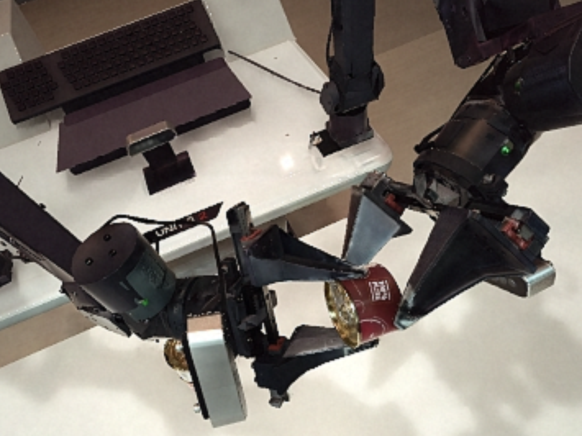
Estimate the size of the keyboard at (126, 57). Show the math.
Actual span ≈ 43.9 cm
Edges: (4, 103), (213, 26)
Apparent span = √((213 − 4)² + (103 − 26)²) = 223 px
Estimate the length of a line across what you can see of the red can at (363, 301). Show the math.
Actual span ≈ 4.3 cm
Edges: (353, 280), (380, 335)
Apparent span = √((380 − 353)² + (335 − 280)²) = 61 px
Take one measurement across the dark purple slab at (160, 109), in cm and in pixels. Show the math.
Actual span ≈ 35.5 cm
Edges: (57, 150), (239, 79)
Apparent span = √((239 − 57)² + (150 − 79)²) = 195 px
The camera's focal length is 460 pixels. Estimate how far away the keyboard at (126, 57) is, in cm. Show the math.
Depth = focal length × actual span ÷ apparent span = 460 × 43.9 ÷ 223 = 90.6 cm
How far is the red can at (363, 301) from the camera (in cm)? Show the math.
Depth = focal length × actual span ÷ apparent span = 460 × 4.3 ÷ 61 = 32.4 cm
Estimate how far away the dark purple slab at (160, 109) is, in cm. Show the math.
Depth = focal length × actual span ÷ apparent span = 460 × 35.5 ÷ 195 = 83.7 cm
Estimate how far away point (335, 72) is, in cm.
63.0
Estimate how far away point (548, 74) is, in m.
0.257
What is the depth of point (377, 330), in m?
0.314
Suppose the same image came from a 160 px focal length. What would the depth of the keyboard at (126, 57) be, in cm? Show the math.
Depth = focal length × actual span ÷ apparent span = 160 × 43.9 ÷ 223 = 31.5 cm
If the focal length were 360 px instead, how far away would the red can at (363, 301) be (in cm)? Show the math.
Depth = focal length × actual span ÷ apparent span = 360 × 4.3 ÷ 61 = 25.4 cm
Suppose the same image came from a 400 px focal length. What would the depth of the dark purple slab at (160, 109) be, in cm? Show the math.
Depth = focal length × actual span ÷ apparent span = 400 × 35.5 ÷ 195 = 72.8 cm
